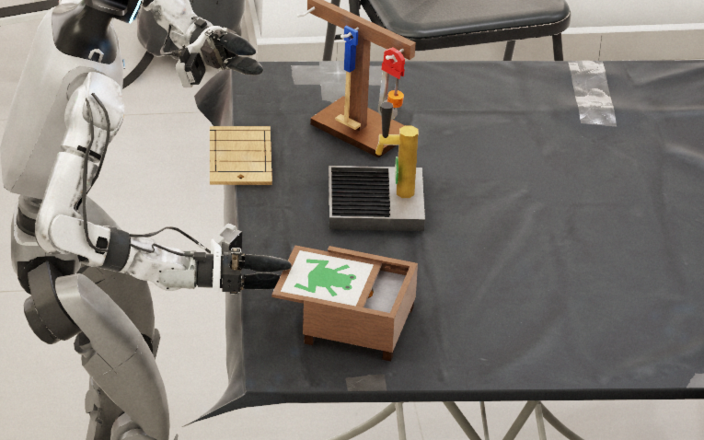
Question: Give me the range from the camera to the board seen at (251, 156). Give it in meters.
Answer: 4.80 m.

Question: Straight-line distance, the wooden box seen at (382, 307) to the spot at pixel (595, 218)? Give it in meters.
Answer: 0.50 m.

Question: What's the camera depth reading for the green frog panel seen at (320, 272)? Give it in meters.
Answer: 4.43 m.

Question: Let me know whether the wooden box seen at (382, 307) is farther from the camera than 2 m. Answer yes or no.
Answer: Yes.

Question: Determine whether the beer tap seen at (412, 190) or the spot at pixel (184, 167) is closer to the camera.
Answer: The beer tap seen at (412, 190).

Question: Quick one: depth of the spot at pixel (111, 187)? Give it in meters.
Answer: 6.00 m.

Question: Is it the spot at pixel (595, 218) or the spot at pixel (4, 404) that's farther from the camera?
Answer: The spot at pixel (4, 404).

